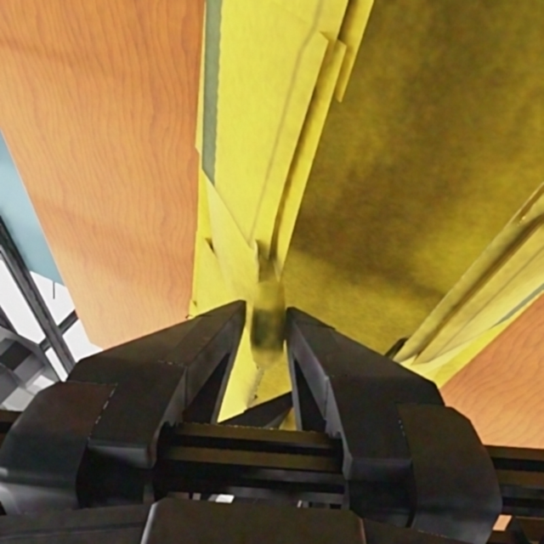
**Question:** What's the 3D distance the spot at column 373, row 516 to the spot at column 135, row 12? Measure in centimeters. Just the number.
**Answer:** 19.2

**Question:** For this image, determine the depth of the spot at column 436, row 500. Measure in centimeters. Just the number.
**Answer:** 7.2

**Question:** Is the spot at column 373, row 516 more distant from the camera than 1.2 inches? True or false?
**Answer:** true

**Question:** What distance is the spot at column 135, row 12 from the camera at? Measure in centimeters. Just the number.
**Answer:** 17.2

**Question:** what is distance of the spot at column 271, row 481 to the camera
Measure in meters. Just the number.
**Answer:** 0.088

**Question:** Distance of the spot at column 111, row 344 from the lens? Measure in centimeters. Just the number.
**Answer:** 41.7

